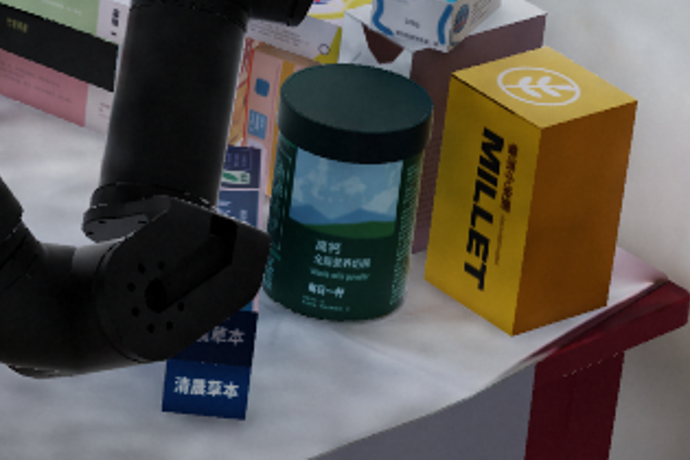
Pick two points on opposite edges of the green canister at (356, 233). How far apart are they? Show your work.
Physical span ~ 9.9 cm
Opposite edges: (267, 223), (411, 240)
Span in pixels = sqrt((411 - 267)**2 + (240 - 223)**2) = 145 px
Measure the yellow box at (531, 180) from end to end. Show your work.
Physical span ~ 20.1 cm
Opposite edges: (510, 337), (549, 48)
Span in pixels = sqrt((549 - 510)**2 + (337 - 48)**2) = 292 px
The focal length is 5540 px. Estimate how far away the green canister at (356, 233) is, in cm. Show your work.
Distance from the camera = focal length * physical span / span in pixels = 5540 * 9.9 / 145 = 378.2 cm
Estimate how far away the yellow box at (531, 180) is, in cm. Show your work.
Distance from the camera = focal length * physical span / span in pixels = 5540 * 20.1 / 292 = 381.3 cm
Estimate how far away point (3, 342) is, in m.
3.308
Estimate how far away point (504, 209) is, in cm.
374.8
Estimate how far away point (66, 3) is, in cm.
396.2
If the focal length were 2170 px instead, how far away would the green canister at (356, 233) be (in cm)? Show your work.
Distance from the camera = focal length * physical span / span in pixels = 2170 * 9.9 / 145 = 148.2 cm
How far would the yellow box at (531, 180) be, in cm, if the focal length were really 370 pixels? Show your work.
Distance from the camera = focal length * physical span / span in pixels = 370 * 20.1 / 292 = 25.5 cm
